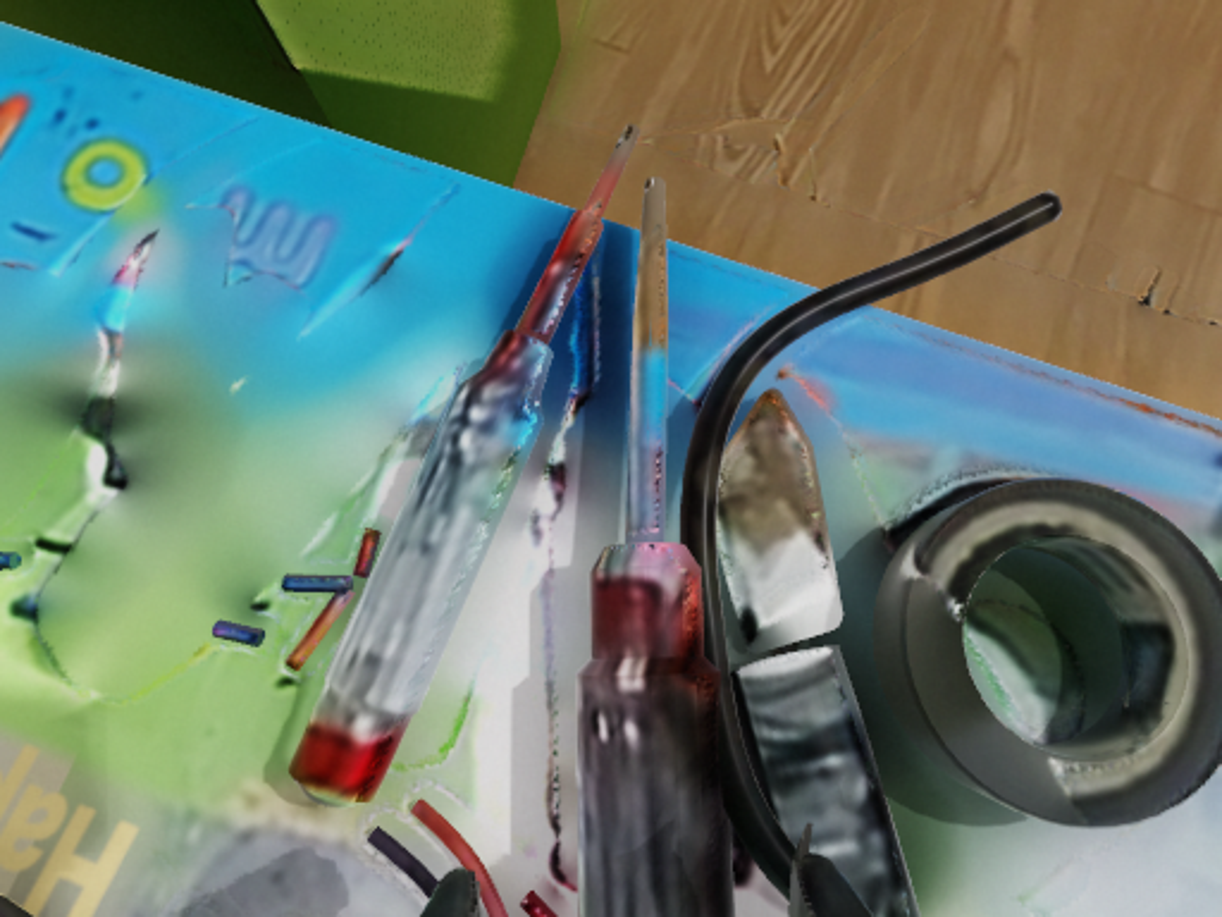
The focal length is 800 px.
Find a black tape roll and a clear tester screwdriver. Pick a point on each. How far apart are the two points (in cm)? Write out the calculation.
Black tape roll: pixel (1103, 528), depth ≈ 13.0 cm
Clear tester screwdriver: pixel (449, 517), depth ≈ 13.2 cm
Difference in the image plane ≈ 10.7 cm
Depth difference = 13.2 − 13.0 = 0.2 cm
Straight-line distance = √(difference in the image plane² + depth difference²) = √(10.7² + 0.2²) = 10.7 cm
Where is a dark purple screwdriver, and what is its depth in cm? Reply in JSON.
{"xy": [643, 801], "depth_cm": 11.5}
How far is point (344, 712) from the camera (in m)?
0.125
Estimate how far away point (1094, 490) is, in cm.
13.2
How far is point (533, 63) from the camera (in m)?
0.461
